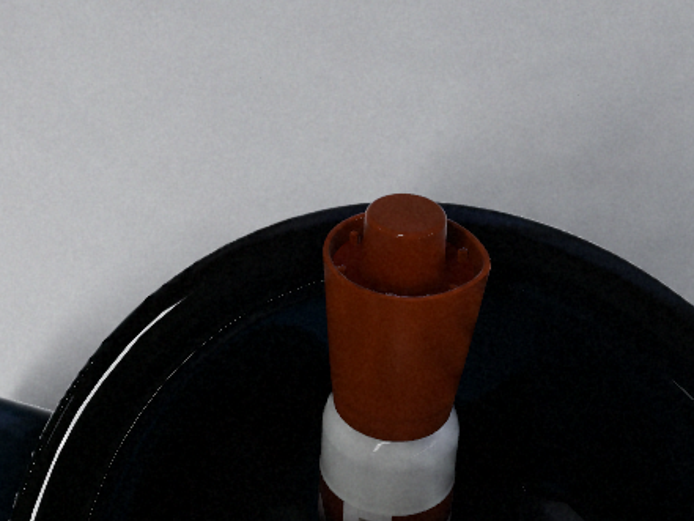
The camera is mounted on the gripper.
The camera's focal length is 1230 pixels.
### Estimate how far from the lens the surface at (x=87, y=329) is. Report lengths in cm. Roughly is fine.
roughly 24 cm

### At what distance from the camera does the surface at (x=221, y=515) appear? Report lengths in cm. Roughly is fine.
roughly 22 cm

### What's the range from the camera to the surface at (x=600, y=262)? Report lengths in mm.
roughly 161 mm

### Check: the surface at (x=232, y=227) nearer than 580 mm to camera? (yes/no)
yes

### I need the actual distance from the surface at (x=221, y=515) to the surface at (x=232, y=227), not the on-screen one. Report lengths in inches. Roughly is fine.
roughly 2 in

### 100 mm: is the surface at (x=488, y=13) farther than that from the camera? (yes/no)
yes

